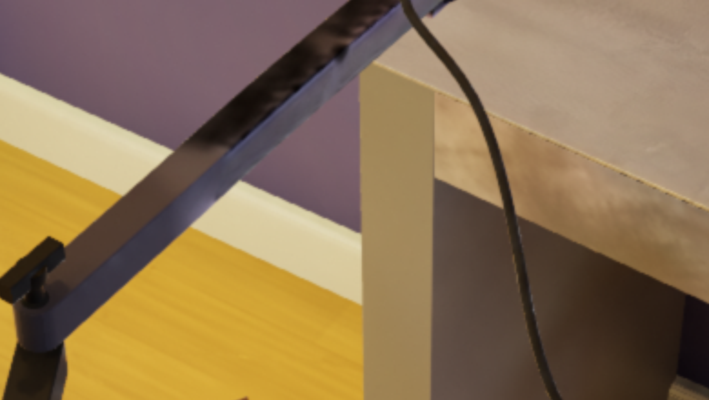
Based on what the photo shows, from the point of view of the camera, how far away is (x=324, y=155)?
258.4 cm

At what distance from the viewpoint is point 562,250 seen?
2072 mm

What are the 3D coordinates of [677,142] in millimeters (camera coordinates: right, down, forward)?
(217, -39, 1697)

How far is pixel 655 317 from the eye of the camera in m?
2.345

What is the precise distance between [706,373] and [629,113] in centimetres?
78.3

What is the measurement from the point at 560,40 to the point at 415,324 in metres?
0.267

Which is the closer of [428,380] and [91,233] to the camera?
[91,233]

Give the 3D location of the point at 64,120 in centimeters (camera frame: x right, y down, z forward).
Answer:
(-32.0, -8.7, 277.7)

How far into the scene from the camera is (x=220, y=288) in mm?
2691

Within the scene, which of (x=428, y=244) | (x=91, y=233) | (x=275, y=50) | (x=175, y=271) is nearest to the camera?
(x=91, y=233)

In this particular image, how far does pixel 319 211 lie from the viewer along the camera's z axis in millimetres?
2645

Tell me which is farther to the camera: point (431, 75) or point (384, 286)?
point (384, 286)

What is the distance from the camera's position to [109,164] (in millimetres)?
2776

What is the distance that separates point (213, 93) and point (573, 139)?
974mm

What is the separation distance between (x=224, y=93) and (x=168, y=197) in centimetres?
148.7

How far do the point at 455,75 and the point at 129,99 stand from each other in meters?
1.548

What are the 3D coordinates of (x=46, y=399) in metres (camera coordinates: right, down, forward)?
(-0.132, 0.085, 1.081)

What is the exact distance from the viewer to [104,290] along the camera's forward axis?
43.82 inches

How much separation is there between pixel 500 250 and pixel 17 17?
3.111ft

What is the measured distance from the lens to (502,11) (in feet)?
5.912

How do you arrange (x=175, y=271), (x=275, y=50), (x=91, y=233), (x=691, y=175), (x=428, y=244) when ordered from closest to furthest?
(x=91, y=233) < (x=691, y=175) < (x=428, y=244) < (x=275, y=50) < (x=175, y=271)

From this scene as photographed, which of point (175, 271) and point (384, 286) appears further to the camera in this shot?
point (175, 271)

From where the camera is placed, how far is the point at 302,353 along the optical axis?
261.9 centimetres
